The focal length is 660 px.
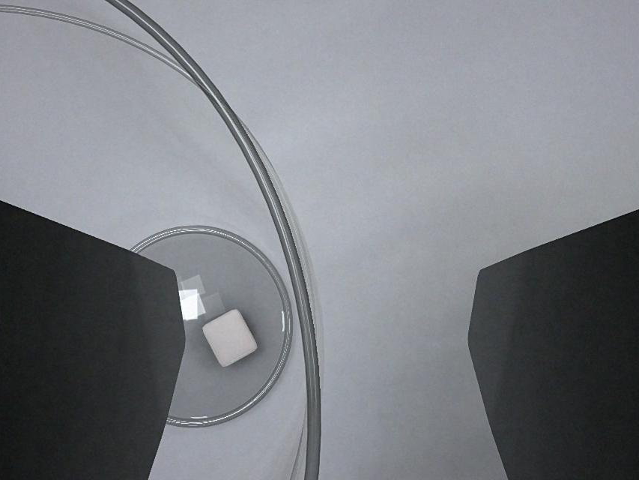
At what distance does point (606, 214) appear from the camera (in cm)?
21.3

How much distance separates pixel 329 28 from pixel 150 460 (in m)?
0.181

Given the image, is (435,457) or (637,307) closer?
(637,307)

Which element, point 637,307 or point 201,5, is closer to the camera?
point 637,307

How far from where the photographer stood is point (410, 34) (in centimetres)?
22.0

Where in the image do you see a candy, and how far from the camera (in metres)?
(229, 331), 0.202 metres

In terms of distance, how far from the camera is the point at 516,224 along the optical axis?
0.213m

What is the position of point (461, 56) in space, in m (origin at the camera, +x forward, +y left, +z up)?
(0.219, -0.048, 0.061)

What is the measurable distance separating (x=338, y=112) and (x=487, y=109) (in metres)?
0.049

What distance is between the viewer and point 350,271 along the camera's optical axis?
0.697 ft

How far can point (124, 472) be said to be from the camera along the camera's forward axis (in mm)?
60

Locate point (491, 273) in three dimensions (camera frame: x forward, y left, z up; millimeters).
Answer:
(72, -19, -4)

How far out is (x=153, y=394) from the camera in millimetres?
68

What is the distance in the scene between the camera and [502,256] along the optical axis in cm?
21.2

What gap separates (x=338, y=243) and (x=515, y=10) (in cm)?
9.9

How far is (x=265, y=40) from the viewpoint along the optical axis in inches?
8.70

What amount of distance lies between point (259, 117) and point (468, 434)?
0.122m
